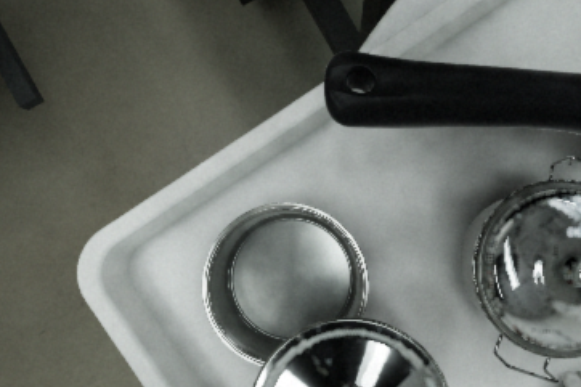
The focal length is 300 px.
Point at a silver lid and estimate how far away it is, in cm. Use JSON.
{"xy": [562, 251], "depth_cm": 15.7}
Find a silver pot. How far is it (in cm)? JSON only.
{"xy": [469, 248], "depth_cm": 18.8}
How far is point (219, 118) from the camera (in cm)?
94.7
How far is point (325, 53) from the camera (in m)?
0.95
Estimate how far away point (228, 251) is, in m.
0.20
